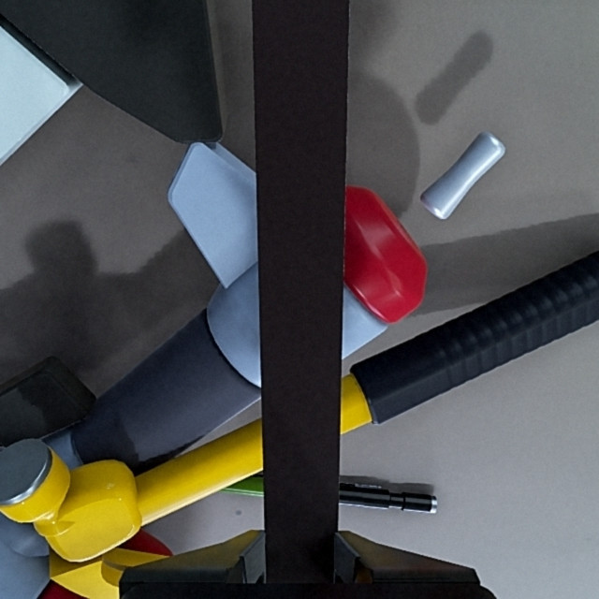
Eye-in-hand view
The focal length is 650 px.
The estimated depth of the spot at 184,496 from the camera is 0.268 m.
In this photo, of the long brownish-grey ruler near 314,42 and the spot at 492,211, the one closer to the camera is the long brownish-grey ruler near 314,42.
As far as I can tell, the spot at 26,299 is 0.296 m from the camera.
